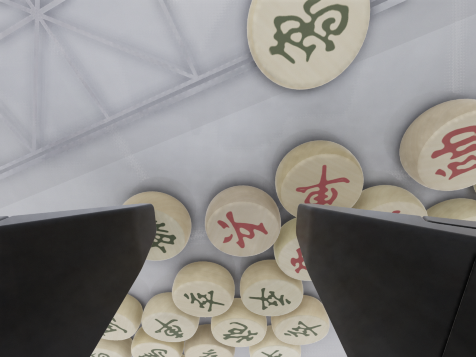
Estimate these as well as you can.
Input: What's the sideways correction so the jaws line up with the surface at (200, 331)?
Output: 22mm left
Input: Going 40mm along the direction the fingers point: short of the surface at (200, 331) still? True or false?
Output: true
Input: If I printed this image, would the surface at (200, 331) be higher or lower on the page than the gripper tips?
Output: lower
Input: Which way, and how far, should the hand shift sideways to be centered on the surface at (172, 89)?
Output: 21mm left
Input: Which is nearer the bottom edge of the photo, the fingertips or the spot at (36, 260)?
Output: the spot at (36, 260)
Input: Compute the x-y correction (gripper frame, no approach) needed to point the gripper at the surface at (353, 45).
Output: 38mm right, 50mm up
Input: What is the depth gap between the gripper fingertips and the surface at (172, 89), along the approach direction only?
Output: about 31mm
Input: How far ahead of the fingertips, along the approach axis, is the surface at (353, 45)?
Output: about 13mm
